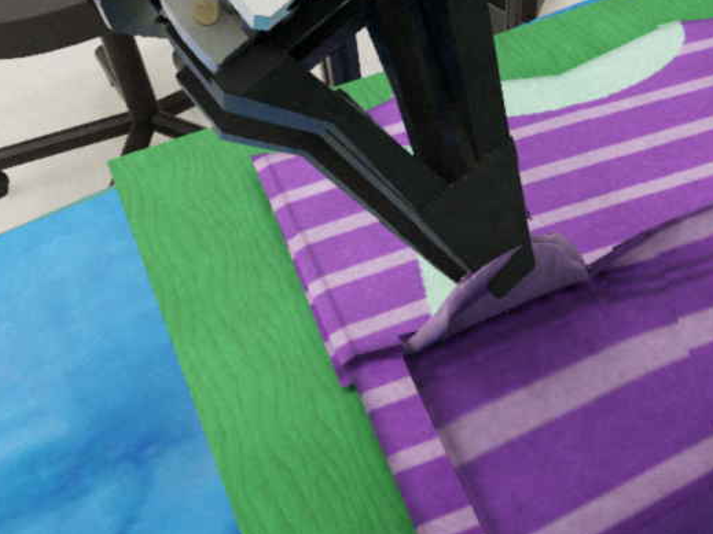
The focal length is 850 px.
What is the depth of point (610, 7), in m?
0.45
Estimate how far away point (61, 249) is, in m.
0.47
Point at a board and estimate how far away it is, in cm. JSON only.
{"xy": [220, 216], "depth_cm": 36.0}
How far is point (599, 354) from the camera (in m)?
0.21
